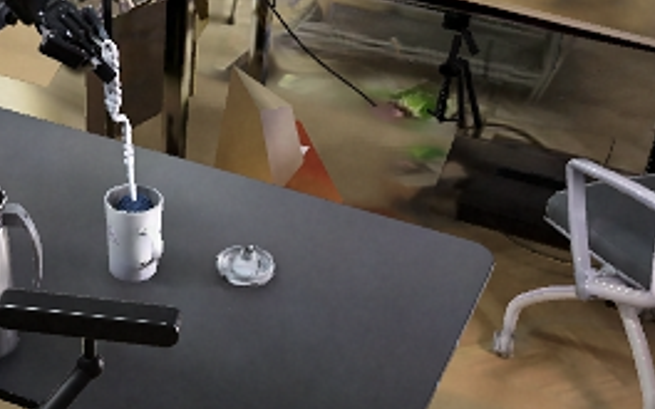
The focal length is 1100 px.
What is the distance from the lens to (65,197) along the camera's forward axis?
183.9cm

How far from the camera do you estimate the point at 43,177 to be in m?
1.888

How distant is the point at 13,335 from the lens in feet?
4.810

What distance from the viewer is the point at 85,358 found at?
40.97 inches

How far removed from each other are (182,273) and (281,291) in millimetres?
155

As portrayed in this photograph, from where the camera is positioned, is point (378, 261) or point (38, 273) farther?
point (378, 261)

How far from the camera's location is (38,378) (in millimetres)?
1436

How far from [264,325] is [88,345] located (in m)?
0.580

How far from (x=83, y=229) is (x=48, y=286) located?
0.548ft

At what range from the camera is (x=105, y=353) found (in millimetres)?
1497

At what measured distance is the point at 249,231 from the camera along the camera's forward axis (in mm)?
1811

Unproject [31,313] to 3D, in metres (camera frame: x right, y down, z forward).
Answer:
(-0.274, 0.101, 1.001)

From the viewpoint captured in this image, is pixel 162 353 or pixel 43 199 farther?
pixel 43 199

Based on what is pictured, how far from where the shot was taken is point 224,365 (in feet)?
4.936

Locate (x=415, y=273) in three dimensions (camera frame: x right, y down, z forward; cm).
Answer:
(13.8, 11.1, 175.9)

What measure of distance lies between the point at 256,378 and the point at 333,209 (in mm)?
484
